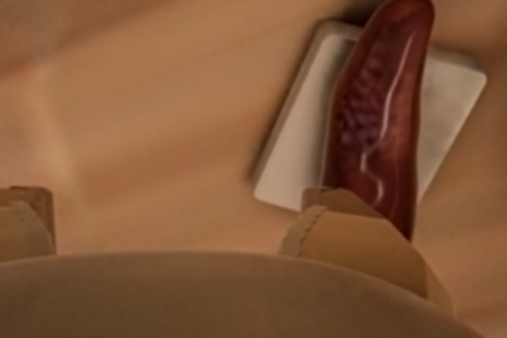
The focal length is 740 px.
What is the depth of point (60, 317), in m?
0.07
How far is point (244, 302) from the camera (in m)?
0.07
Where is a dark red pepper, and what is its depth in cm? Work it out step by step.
Location: (386, 68)
Opposite edges: (329, 110), (420, 119)
Size in the image = √((420 - 329)² + (119 - 110)²) = 91 px
Real size ≈ 3.7 cm
Distance = focal length · real size / size in the image = 740 · 3.7 / 91 = 30.1 cm
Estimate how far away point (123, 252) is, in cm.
8.4
